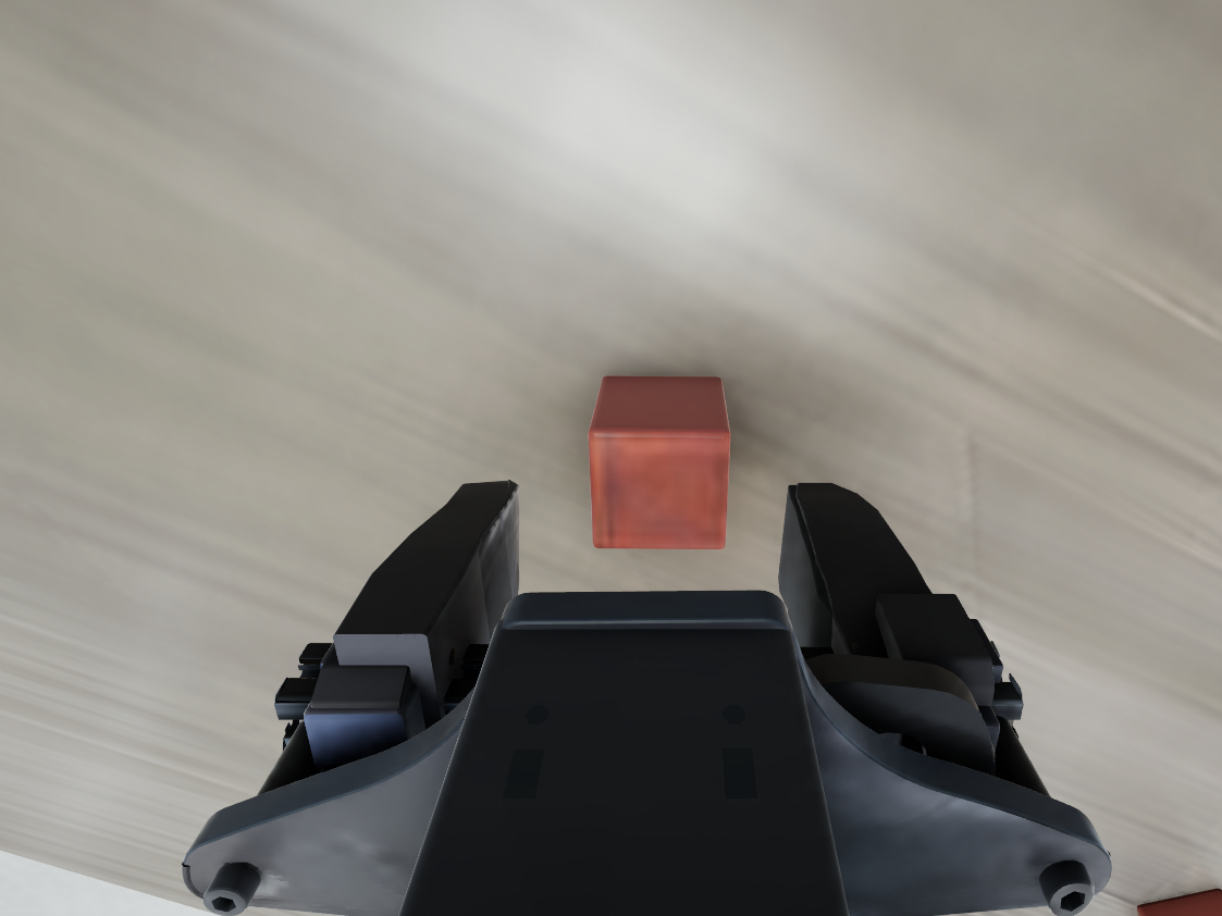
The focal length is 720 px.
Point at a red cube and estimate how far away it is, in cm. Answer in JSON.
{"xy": [677, 496], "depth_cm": 15.0}
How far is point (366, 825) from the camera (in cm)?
7.6
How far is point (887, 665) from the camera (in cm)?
8.3
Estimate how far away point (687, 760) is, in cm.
5.3
